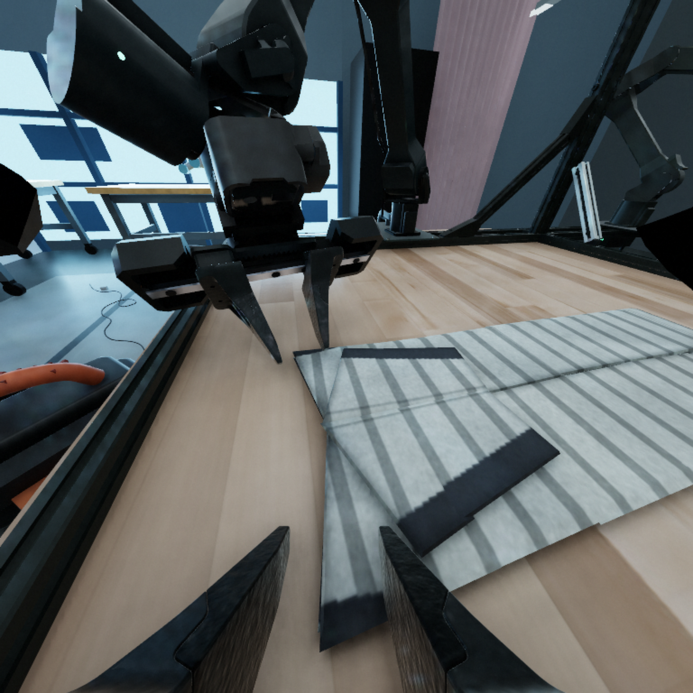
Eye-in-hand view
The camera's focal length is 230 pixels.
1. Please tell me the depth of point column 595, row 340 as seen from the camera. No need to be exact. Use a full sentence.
Point column 595, row 340 is at a depth of 22 cm.
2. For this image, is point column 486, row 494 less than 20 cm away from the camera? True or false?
True
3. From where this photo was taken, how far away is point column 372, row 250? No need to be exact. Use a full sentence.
Relative to the camera, point column 372, row 250 sits at a depth of 21 cm.
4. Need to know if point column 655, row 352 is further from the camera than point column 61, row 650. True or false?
True
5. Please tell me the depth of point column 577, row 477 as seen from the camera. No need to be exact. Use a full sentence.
Measured from the camera, point column 577, row 477 is 12 cm away.
